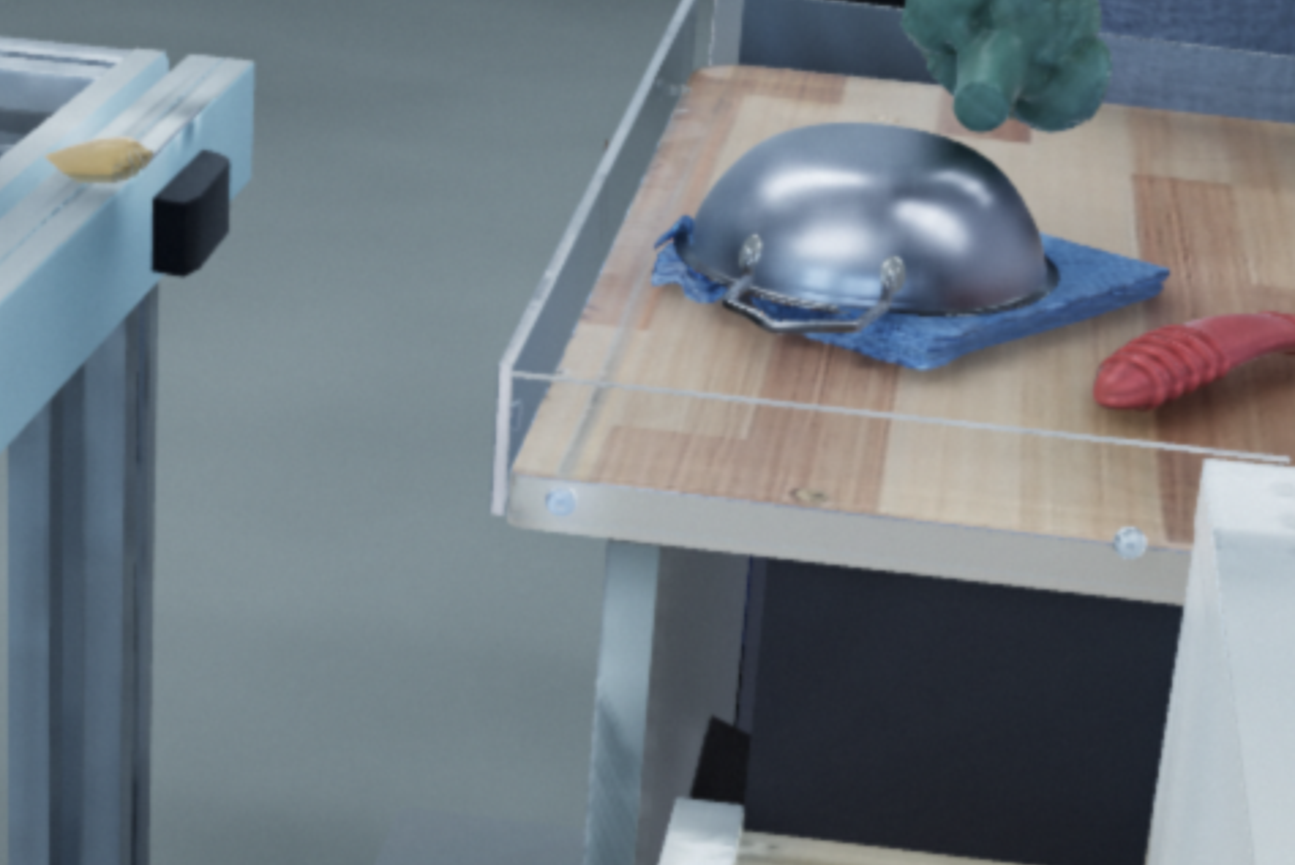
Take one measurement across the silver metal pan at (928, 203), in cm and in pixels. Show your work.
True size ~ 8.8 cm
Opposite edges: (676, 248), (1024, 203)
Apparent size = sqrt((1024 - 676)**2 + (248 - 203)**2) = 351 px
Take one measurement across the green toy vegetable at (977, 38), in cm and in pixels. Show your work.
True size ~ 4.8 cm
Opposite edges: (907, 38), (1095, 38)
Apparent size = 1095 - 907 = 188 px
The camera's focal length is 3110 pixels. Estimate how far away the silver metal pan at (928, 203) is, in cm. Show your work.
Distance from the camera = focal length * true size / apparent size = 3110 * 8.8 / 351 = 78.0 cm
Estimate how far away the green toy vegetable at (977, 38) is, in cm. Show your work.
Distance from the camera = focal length * true size / apparent size = 3110 * 4.8 / 188 = 79.4 cm
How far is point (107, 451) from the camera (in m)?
1.004
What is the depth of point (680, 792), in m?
0.818
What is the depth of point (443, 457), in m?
2.136
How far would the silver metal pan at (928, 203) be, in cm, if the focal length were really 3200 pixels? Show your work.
Distance from the camera = focal length * true size / apparent size = 3200 * 8.8 / 351 = 80.2 cm
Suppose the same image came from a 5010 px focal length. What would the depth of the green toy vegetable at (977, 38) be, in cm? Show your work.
Distance from the camera = focal length * true size / apparent size = 5010 * 4.8 / 188 = 127.9 cm
